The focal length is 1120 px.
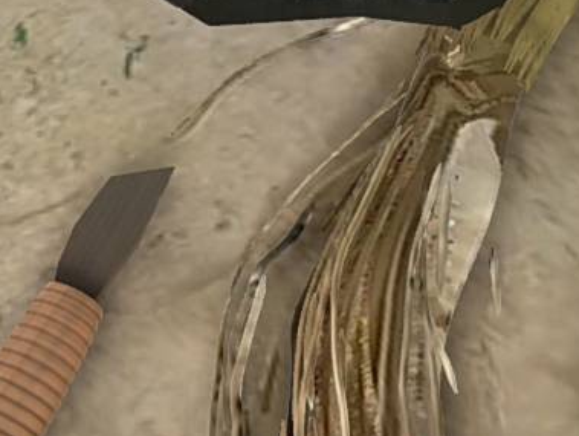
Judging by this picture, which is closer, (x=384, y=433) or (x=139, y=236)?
(x=384, y=433)

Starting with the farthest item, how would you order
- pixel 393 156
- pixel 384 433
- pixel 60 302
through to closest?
pixel 393 156, pixel 60 302, pixel 384 433

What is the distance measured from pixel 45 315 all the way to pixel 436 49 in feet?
0.494

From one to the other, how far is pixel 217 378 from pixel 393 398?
54 mm

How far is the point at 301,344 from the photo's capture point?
1.036 feet

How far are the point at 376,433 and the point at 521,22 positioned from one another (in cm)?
14.6

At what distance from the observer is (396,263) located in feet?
1.082

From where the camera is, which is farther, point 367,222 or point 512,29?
point 512,29

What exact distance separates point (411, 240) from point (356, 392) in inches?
1.94

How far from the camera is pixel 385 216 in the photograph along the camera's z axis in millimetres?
339

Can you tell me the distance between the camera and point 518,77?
361 mm

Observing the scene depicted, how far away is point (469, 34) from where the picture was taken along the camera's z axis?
0.365m

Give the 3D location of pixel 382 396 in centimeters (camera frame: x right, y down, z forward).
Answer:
(2.5, 4.9, 31.1)

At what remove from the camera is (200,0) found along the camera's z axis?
0.730 feet

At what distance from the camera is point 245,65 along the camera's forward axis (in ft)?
1.288

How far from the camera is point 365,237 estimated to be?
0.338m

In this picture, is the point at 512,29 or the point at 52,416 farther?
the point at 512,29

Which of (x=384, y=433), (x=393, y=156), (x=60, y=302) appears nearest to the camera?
(x=384, y=433)

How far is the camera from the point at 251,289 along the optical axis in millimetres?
344

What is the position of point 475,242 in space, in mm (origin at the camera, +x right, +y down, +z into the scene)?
(56, 7, 338)

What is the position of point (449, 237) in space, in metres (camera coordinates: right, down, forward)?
(0.047, 0.006, 0.334)
